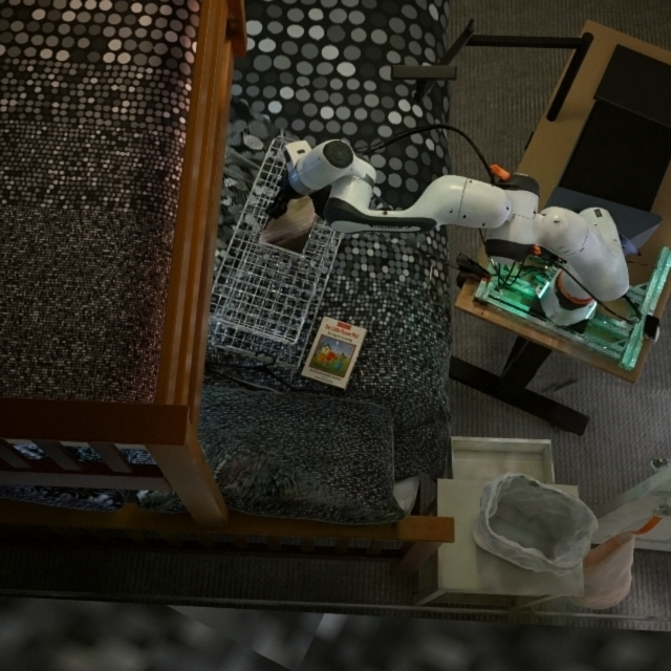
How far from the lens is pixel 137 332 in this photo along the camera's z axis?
5.267 ft

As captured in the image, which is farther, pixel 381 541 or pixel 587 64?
pixel 587 64

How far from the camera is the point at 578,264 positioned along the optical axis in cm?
220.7

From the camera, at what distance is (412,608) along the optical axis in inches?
115.85

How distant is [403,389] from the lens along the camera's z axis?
253.1 centimetres

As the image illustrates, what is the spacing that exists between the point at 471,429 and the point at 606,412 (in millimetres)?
518

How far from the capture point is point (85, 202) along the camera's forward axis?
1.69 metres

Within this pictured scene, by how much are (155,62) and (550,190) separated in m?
1.46

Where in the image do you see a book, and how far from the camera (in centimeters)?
[340, 361], 251.9 centimeters

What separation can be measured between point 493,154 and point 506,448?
1.52m

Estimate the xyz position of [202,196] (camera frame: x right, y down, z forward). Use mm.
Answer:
(-259, -271, 1719)

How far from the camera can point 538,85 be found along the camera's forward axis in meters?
3.81

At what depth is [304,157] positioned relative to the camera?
207.3 cm

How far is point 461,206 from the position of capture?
2.01m

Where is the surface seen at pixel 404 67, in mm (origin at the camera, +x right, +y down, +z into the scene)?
(182, -708, 2329)

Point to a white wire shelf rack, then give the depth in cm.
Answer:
[257,331], 218.2 cm

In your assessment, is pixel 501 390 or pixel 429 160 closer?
pixel 429 160

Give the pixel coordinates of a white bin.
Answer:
(522, 526)

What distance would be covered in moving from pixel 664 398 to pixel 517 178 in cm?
160.5

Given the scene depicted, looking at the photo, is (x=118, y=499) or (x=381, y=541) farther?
(x=381, y=541)
